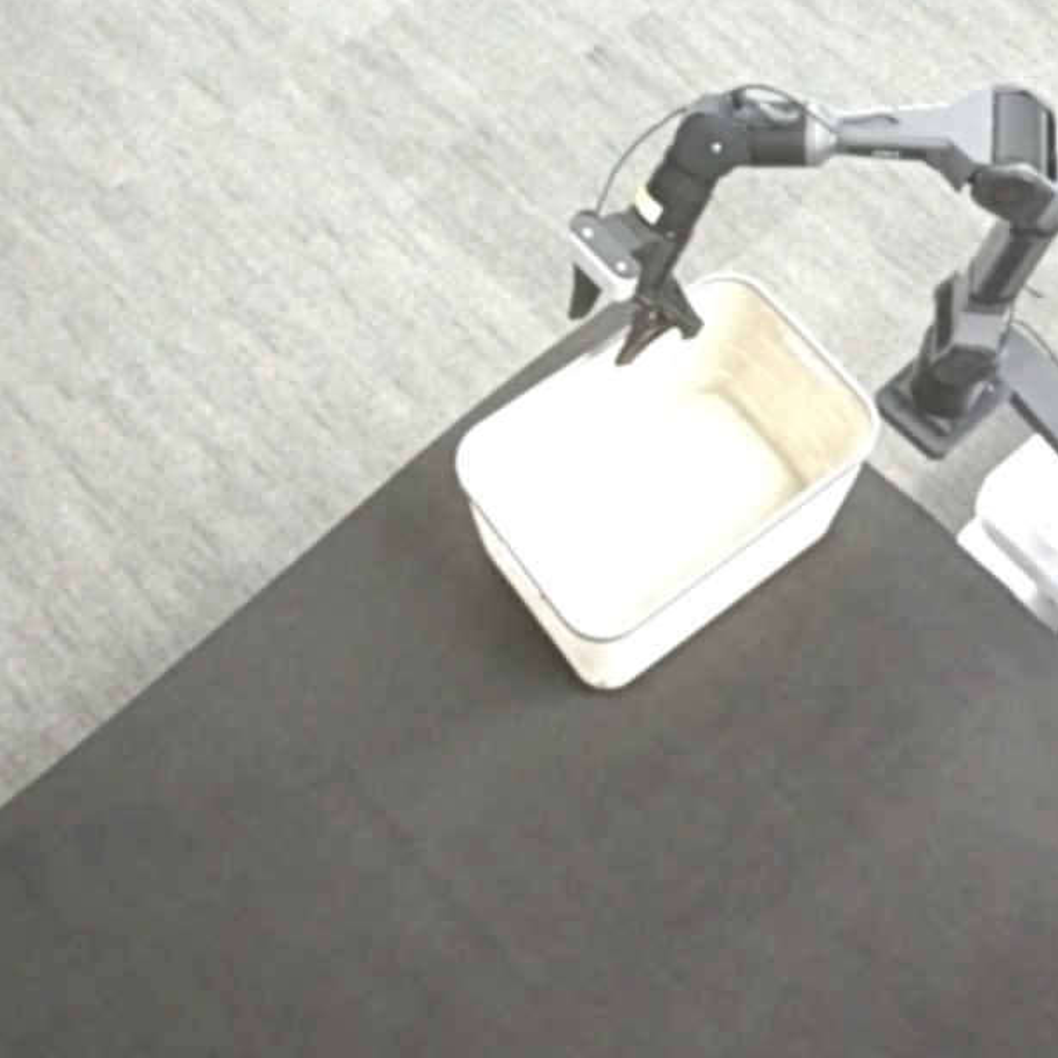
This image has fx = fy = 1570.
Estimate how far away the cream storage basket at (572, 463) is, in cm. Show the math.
Actual span ≈ 36.9 cm
Edges: (512, 583), (824, 349)
Apparent span = √((824 − 512)² + (583 − 349)²) = 390 px
Distance = focal length × actual span ÷ apparent span = 1570 × 36.9 ÷ 390 = 148.5 cm
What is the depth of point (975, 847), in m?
1.483
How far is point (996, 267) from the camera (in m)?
1.425
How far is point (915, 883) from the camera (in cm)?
146.2
